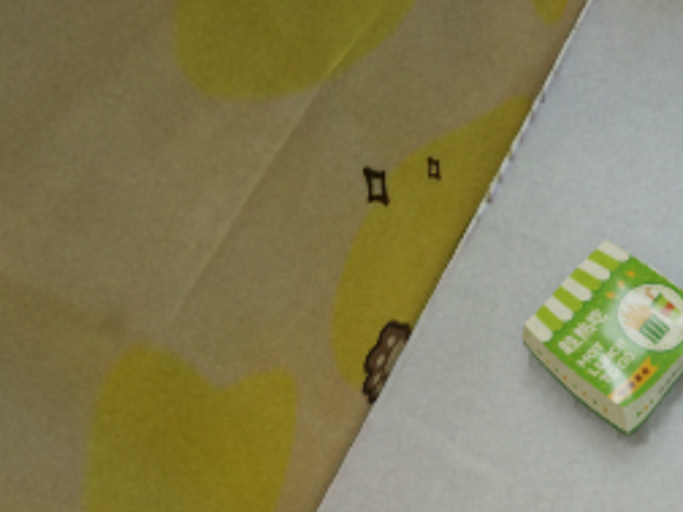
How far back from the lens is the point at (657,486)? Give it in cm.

46.4 cm

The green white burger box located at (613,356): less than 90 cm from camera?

yes

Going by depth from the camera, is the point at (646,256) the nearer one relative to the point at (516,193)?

yes

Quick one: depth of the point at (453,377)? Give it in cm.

57.3 cm

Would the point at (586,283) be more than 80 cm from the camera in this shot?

no

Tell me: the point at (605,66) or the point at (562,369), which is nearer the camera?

the point at (562,369)

